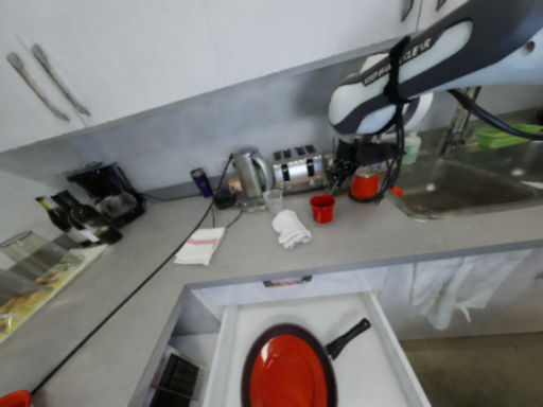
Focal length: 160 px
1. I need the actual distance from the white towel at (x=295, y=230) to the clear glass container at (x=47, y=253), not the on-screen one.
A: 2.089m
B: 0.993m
B
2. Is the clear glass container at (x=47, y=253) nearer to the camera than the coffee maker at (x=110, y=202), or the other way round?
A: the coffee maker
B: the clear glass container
B
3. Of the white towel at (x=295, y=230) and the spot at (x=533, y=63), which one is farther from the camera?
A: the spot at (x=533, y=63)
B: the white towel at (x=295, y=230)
B
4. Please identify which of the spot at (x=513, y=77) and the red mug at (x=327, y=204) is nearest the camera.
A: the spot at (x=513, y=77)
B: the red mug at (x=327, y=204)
A
